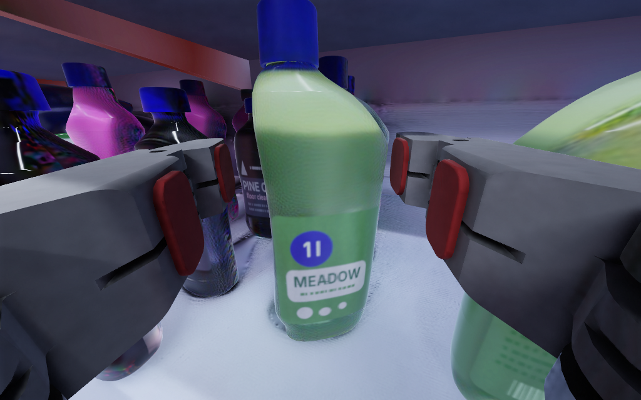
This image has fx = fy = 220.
Q1. what depth is the spot at pixel (124, 300) at
No need to be exact.
A1. 5 cm

Q2. For the spot at pixel (422, 195) and the spot at pixel (597, 257), which is farther from the camera?
A2. The spot at pixel (422, 195)

Q3. Depth order question: does the spot at pixel (576, 3) come after the spot at pixel (291, 230) going away from the camera? Yes or no?
A3. Yes

Q4. what is distance of the spot at pixel (186, 91) to the camera
No need to be exact.
A4. 30 cm

Q5. Can you estimate how far the spot at pixel (345, 92) is from the spot at pixel (422, 195)? No need to be exact.
A5. 7 cm

